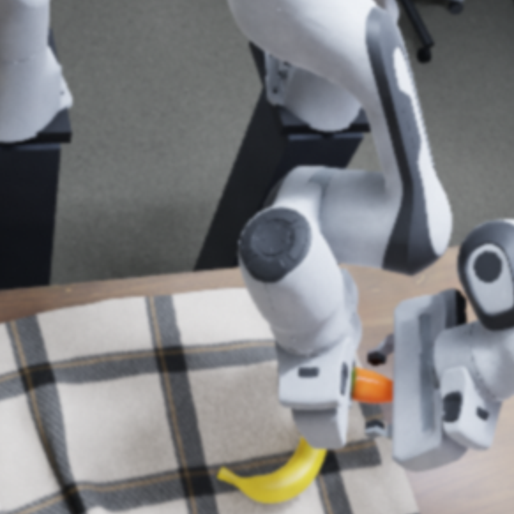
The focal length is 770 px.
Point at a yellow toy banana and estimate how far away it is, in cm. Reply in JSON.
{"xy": [265, 484], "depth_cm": 92.0}
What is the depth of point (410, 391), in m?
0.86
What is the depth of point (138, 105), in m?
2.32
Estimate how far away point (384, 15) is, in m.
0.65
